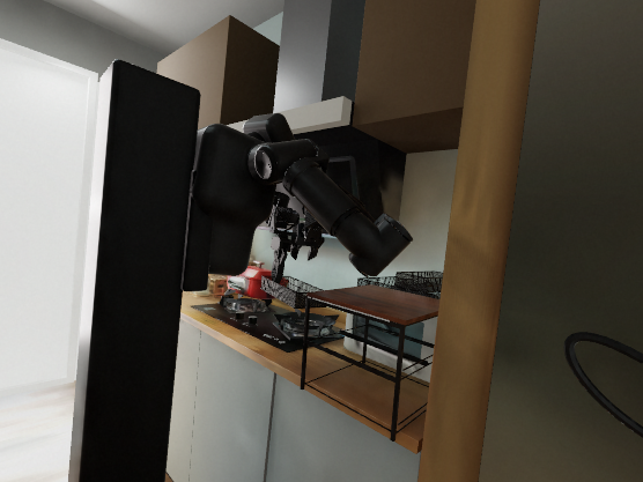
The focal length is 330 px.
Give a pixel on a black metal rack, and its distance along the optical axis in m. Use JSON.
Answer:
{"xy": [390, 350], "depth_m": 0.885}

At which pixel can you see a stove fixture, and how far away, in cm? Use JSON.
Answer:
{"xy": [282, 317], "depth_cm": 137.0}

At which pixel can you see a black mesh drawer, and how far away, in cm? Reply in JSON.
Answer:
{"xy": [292, 288], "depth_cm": 126.7}

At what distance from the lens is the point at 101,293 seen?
69.6 centimetres

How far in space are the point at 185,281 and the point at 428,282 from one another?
697 mm

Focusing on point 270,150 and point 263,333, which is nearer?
point 270,150

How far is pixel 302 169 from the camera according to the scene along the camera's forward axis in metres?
0.718

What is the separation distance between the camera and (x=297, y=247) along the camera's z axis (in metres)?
1.107

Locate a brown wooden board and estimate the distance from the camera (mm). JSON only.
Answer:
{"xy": [413, 308], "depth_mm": 819}

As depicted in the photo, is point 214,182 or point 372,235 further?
point 214,182

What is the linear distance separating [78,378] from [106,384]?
118mm

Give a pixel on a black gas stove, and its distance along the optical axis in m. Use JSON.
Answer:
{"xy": [223, 314], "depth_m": 1.534}

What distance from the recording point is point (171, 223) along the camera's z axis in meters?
0.777

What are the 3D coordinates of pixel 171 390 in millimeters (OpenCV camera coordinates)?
(-362, 361, 812)

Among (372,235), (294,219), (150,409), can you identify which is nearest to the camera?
(372,235)

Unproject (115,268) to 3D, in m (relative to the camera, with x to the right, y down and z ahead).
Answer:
(-0.431, 0.058, 0.708)

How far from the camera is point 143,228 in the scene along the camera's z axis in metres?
0.739

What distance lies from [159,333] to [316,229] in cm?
47.1

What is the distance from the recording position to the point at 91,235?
74.6 centimetres

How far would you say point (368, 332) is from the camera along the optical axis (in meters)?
1.159

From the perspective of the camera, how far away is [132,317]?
738 millimetres

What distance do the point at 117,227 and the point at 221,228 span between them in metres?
0.222
